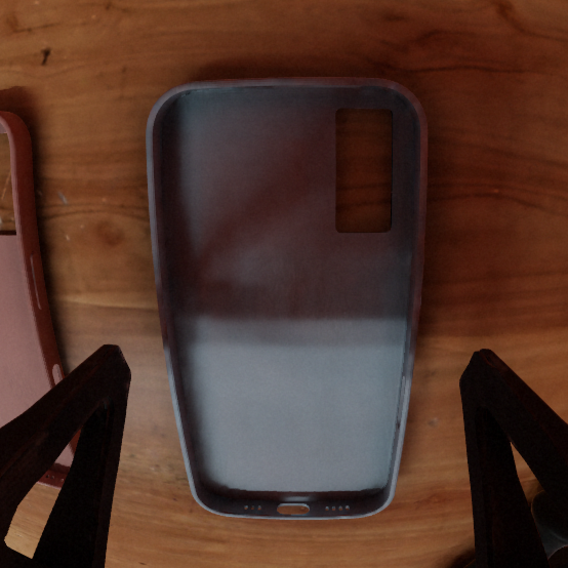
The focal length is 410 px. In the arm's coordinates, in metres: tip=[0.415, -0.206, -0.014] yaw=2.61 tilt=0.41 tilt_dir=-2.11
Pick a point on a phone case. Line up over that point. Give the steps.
Phone case: at (312, 417)
Where the gripper would land: (296, 336)
Gap right in the image: about 0.006 m
Gap up in the image: about -0.031 m
Image right, in the arm's axes = (cos(yaw), sin(yaw)) = (cos(2.61), sin(2.61)) = (-0.862, 0.507)
Image up, in the arm's axes = (-sin(yaw), cos(yaw)) = (-0.507, -0.862)
Move = gap right * image right + gap up * image up = 0.006 * (-0.862, 0.507) + (-0.031) * (-0.507, -0.862) = (0.011, 0.030) m
Target = tip + move = (0.415, -0.206) + (0.011, 0.030) = (0.426, -0.176) m
Length of the move = sqrt(0.011^2 + 0.030^2) = 0.032 m
Lined up before the move (within 0.02 m)? 0.032 >= 0.02, so no
